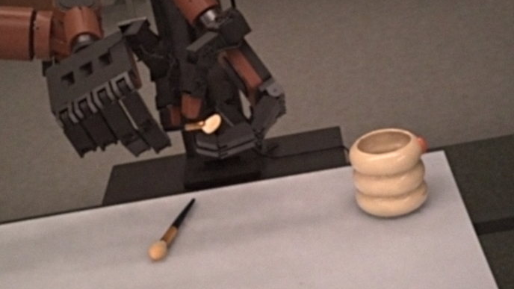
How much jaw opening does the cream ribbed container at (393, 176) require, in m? 0.10
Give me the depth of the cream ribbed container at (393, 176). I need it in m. 1.55
